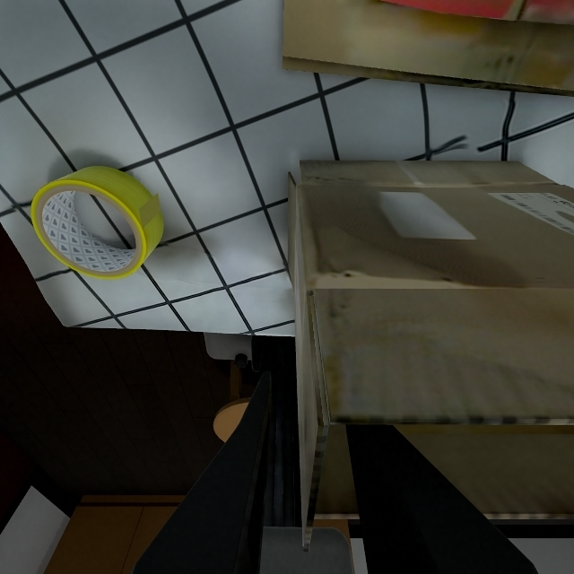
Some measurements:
The spot at pixel (x=169, y=323) and the spot at pixel (x=512, y=273): which one is nearer to the camera? The spot at pixel (x=512, y=273).
The spot at pixel (x=183, y=327) and the spot at pixel (x=80, y=21): which one is nearer to the camera? The spot at pixel (x=80, y=21).
The spot at pixel (x=496, y=30) and the spot at pixel (x=326, y=209): which one is nearer to the camera? The spot at pixel (x=326, y=209).
Does the gap between the lens and the spot at pixel (x=477, y=216) exceed 10 in? True or false? False.
If you measured straight from the spot at pixel (x=326, y=209) to the spot at pixel (x=80, y=21) with a ruler, what would you get in inches? A rough figure will do. 9 in.
